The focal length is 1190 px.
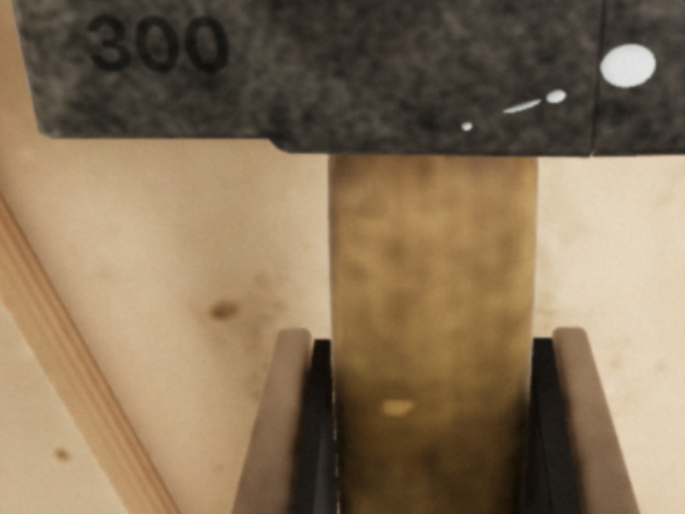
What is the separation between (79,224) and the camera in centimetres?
21.9

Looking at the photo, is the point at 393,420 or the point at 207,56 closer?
the point at 207,56

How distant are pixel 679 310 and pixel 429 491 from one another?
9.9 centimetres

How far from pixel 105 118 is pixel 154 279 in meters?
0.12

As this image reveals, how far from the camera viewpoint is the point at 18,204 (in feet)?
0.71

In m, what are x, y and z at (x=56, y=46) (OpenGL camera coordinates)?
(-0.025, 0.019, -0.107)

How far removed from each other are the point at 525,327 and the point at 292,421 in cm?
2.7

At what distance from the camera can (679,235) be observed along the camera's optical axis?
0.21 m

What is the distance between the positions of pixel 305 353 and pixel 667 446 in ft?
0.41

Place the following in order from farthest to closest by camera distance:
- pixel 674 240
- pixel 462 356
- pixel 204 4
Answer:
1. pixel 674 240
2. pixel 462 356
3. pixel 204 4

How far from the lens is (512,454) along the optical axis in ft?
0.46

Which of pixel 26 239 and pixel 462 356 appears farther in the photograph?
pixel 26 239

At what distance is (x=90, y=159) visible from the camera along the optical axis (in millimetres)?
211

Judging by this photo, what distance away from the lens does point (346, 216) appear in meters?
0.12

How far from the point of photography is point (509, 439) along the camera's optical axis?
137 mm

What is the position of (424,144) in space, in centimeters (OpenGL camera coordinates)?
(0.8, 1.0, -11.0)

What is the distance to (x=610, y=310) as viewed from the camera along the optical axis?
0.732 feet

